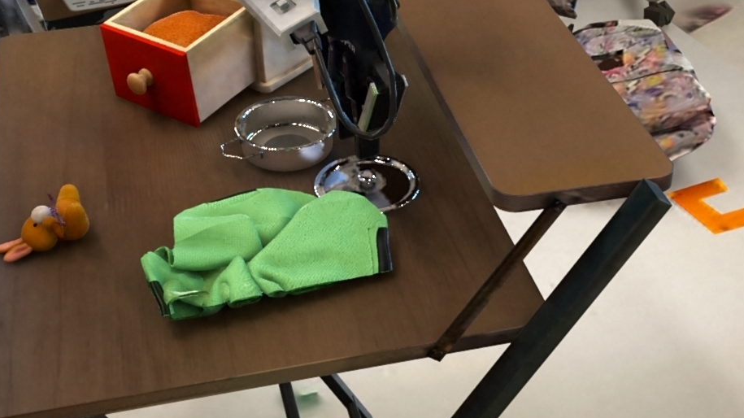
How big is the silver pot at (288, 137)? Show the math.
Actual span ≈ 9.3 cm
Edges: (235, 131), (332, 135)
Span in the image = √((332 - 235)² + (135 - 131)²) = 97 px
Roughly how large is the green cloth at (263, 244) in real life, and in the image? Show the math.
Actual span ≈ 21.0 cm
Edges: (144, 272), (385, 216)
Span in the image = √((385 - 144)² + (272 - 216)²) = 247 px
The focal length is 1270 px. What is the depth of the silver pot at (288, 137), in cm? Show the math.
Distance = focal length · actual span / span in the image = 1270 · 9.3 / 97 = 121.8 cm
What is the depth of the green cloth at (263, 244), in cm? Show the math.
Distance = focal length · actual span / span in the image = 1270 · 21.0 / 247 = 108.0 cm
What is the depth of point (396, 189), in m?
1.181
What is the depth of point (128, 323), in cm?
102.9
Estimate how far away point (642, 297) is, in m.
2.168
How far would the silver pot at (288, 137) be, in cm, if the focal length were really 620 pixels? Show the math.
Distance = focal length · actual span / span in the image = 620 · 9.3 / 97 = 59.4 cm
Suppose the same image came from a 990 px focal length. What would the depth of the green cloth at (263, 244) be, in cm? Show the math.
Distance = focal length · actual span / span in the image = 990 · 21.0 / 247 = 84.2 cm
